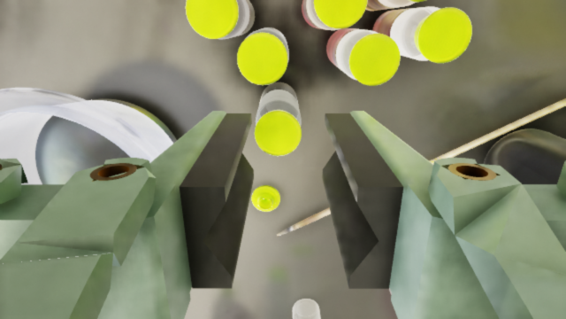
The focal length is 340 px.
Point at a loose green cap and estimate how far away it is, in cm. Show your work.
Location: (266, 200)
Opposite edges: (256, 188), (275, 208)
Apparent span = √((275 - 256)² + (208 - 188)²) = 28 px
True span ≈ 1.6 cm
Depth = focal length · true span / apparent span = 340 · 1.6 / 28 = 19.4 cm
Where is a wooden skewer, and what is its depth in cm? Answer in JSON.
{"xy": [446, 155], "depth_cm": 18.3}
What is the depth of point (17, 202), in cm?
4.9
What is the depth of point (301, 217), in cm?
20.1
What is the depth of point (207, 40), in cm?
16.4
